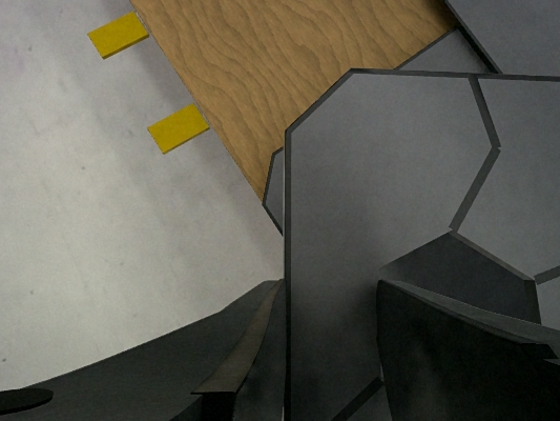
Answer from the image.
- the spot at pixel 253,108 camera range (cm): 19.3
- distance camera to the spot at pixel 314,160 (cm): 10.0
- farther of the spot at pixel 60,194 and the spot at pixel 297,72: spot at pixel 60,194
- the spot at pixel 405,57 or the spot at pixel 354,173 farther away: spot at pixel 405,57
